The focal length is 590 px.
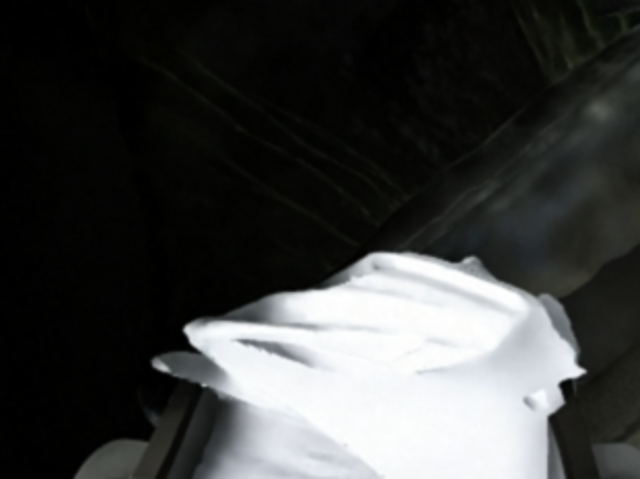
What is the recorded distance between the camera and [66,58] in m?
0.51

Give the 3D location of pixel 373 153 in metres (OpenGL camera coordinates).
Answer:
(0.068, 0.108, -0.706)

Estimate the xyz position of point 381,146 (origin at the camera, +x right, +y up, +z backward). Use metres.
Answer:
(0.078, 0.116, -0.712)

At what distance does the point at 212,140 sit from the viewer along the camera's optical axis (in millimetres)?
422

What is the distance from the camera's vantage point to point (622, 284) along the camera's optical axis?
0.46 meters

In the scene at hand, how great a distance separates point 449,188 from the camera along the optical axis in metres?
0.21

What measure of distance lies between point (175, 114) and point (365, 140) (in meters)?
0.32

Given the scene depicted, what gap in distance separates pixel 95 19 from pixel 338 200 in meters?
0.23

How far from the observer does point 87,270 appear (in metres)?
0.35

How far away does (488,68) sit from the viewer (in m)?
0.68

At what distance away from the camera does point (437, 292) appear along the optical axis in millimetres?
114

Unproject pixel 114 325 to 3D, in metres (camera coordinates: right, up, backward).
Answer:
(-0.103, -0.041, -0.340)

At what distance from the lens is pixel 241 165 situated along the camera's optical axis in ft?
1.43

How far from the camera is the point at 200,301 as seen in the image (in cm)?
30.4
